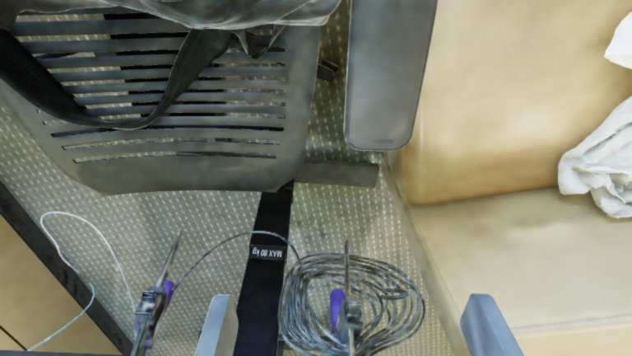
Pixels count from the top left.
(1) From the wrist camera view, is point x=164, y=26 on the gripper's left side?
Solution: Yes
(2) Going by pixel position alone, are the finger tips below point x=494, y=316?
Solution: No.
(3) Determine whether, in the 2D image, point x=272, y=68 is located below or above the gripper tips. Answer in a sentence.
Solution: Point x=272, y=68 appears above the gripper tips in the 2D image.
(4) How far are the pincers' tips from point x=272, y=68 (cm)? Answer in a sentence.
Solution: The distance from the fingertips to point x=272, y=68 is 36.4 cm.
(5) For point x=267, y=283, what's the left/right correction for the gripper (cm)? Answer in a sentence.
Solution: In the left-right direction, point x=267, y=283 is displaced from the claw by 9.7 cm left.
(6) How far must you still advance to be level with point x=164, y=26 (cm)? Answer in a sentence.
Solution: Along the tool axis, point x=164, y=26 sits beyond the tool tip by 38.8 cm.
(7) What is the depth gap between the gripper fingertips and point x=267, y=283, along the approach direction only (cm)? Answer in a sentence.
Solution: The forward offset of point x=267, y=283 from the gripper's fingertips along the tool axis is 25.9 cm.
